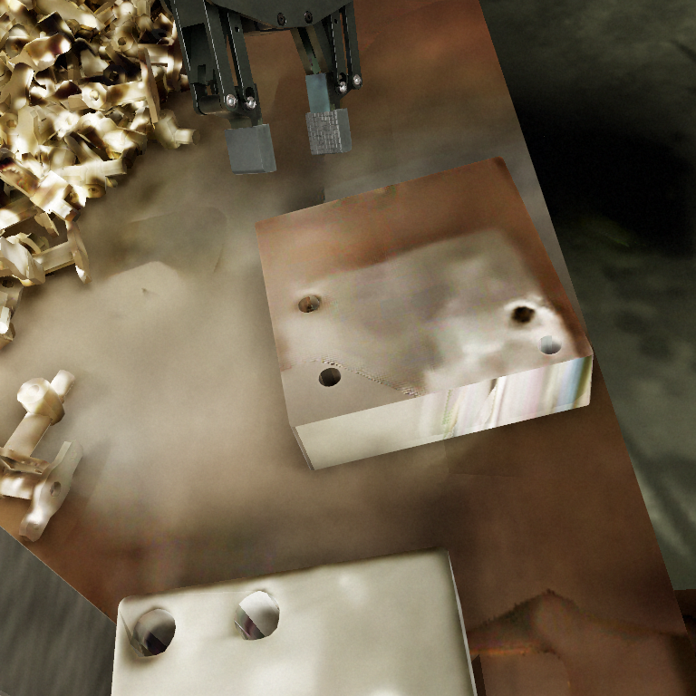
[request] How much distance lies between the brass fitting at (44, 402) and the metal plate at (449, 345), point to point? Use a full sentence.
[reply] The distance separating the brass fitting at (44, 402) and the metal plate at (449, 345) is roughly 0.17 meters.
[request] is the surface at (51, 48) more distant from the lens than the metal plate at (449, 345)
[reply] yes
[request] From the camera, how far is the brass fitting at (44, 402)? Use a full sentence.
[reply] Relative to the camera, the brass fitting at (44, 402) sits at a depth of 0.35 meters.
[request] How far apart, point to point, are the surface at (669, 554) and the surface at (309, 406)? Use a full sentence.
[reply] The estimated distance from the surface at (309, 406) to the surface at (669, 554) is 0.91 meters.
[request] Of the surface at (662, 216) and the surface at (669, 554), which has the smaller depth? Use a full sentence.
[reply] Between the surface at (662, 216) and the surface at (669, 554), the one that comes first in depth is the surface at (669, 554).
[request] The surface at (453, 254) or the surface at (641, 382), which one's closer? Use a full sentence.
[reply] In this photo, of the surface at (641, 382) and the surface at (453, 254), the one closer to the camera is the surface at (453, 254).
